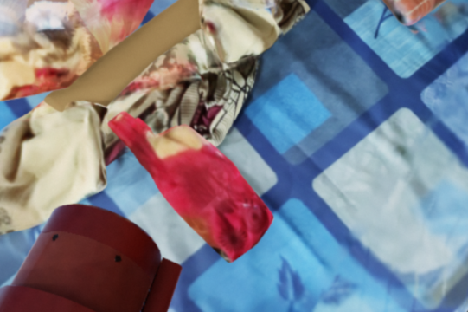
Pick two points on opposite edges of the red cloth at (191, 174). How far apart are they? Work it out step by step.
Physical size ≈ 8.5 cm
Opposite edges: (164, 198), (220, 151)
Size in pixels = √((220 − 164)² + (198 − 151)²) = 73 px
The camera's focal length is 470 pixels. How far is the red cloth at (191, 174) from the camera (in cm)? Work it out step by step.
Depth = focal length × physical size / size in pixels = 470 × 8.5 / 73 = 54.7 cm
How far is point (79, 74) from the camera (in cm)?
56.6
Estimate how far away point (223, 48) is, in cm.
59.1
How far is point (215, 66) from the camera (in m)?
0.622
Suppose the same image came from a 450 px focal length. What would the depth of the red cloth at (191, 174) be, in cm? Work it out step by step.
Depth = focal length × physical size / size in pixels = 450 × 8.5 / 73 = 52.4 cm
